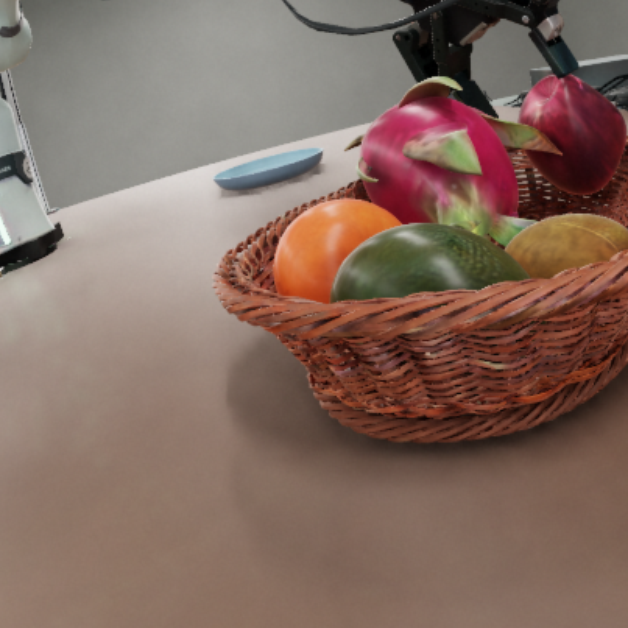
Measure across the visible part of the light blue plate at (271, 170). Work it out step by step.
Actual span ≈ 18.2 cm
Edge pixels: (216, 185), (322, 156)
Span in pixels = √((322 − 216)² + (185 − 156)²) = 110 px
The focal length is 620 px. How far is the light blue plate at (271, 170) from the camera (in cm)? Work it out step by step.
Distance from the camera = focal length × actual span ÷ span in pixels = 620 × 18.2 ÷ 110 = 102.6 cm
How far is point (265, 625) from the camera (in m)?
0.169
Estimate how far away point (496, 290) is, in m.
0.191
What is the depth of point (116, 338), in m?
0.451
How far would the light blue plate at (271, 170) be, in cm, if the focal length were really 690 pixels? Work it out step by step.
Distance from the camera = focal length × actual span ÷ span in pixels = 690 × 18.2 ÷ 110 = 114.2 cm
